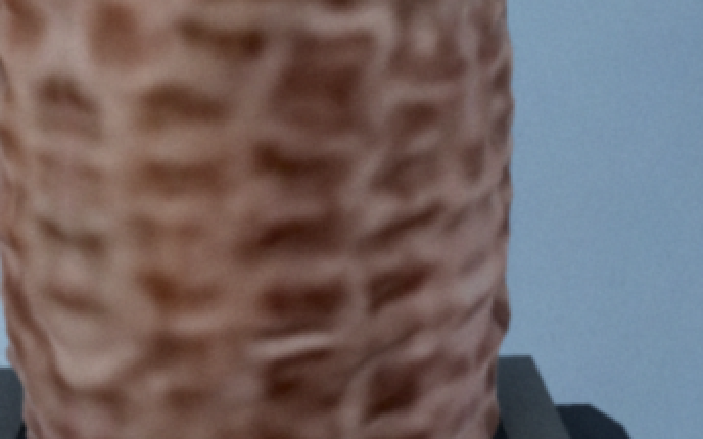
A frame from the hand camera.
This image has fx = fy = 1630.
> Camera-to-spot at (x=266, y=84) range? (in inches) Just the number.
4.2
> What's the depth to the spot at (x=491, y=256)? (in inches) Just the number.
4.8
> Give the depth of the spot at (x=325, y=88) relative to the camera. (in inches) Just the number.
4.3
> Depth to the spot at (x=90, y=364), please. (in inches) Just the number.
4.6
